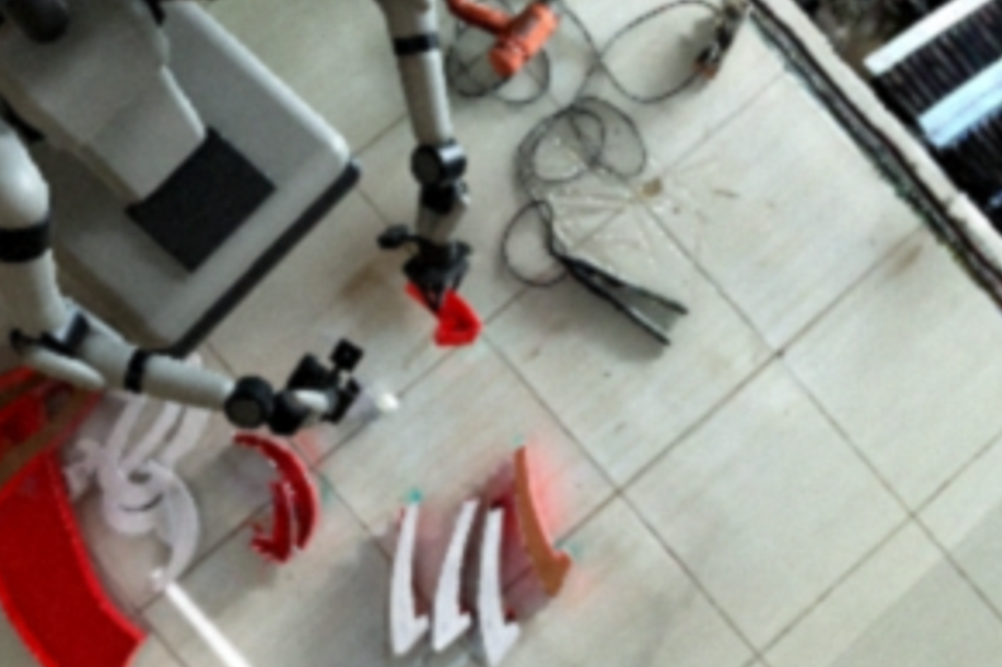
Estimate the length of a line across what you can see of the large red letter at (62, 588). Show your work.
Real size ≈ 16.8 cm
Endpoints: (7, 615), (93, 574)
Size in the image = √((93 - 7)² + (615 - 574)²) = 95 px
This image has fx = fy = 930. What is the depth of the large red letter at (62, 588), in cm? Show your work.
Depth = focal length · real size / size in the image = 930 · 16.8 / 95 = 164.5 cm
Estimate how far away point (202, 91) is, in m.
1.507
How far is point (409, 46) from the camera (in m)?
1.247
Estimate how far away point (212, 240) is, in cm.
148.4
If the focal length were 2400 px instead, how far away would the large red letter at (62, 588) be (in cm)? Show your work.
Depth = focal length · real size / size in the image = 2400 · 16.8 / 95 = 424.4 cm
